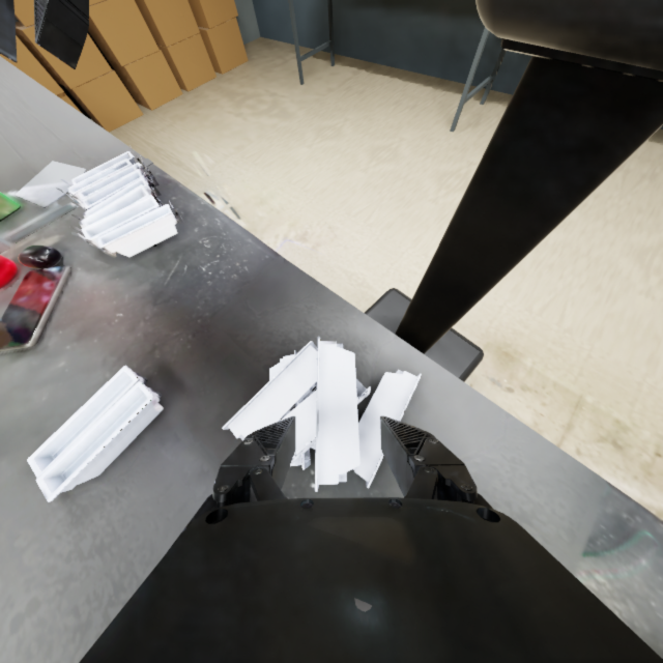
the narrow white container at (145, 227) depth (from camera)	0.394 meters
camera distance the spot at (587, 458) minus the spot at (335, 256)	-0.599 meters
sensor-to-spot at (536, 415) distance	1.076 meters
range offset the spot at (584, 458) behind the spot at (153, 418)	0.700 meters
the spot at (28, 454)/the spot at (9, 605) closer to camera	The spot at (9, 605)
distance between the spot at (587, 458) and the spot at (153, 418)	1.654 meters
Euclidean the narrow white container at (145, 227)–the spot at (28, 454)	0.377 meters
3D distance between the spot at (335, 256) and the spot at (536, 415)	1.489 meters
